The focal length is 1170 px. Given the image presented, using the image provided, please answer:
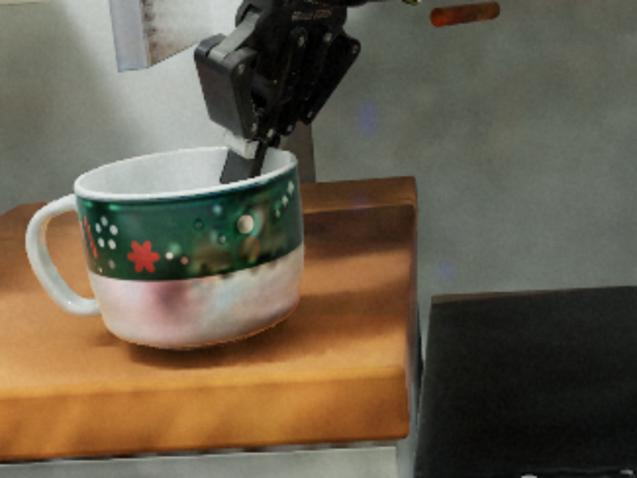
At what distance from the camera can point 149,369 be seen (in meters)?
0.605

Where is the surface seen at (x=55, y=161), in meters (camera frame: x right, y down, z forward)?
(-0.347, -0.103, 1.537)

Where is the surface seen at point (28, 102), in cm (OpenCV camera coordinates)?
(-38.0, -17.9, 152.0)

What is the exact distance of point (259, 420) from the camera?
58.5 centimetres

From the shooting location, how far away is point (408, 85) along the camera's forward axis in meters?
1.528

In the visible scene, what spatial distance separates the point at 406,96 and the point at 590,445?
2.698ft

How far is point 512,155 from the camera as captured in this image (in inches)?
61.09

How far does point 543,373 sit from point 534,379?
15 millimetres

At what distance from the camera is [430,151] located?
154.8 centimetres

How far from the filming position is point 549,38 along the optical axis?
1.520 metres

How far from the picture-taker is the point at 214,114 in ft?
2.059

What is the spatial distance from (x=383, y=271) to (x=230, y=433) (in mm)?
209

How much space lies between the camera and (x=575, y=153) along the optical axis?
155.3 centimetres

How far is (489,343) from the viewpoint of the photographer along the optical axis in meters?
1.002

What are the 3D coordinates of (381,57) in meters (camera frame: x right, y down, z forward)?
(0.082, -0.238, 1.520)

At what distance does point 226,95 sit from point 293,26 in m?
0.053
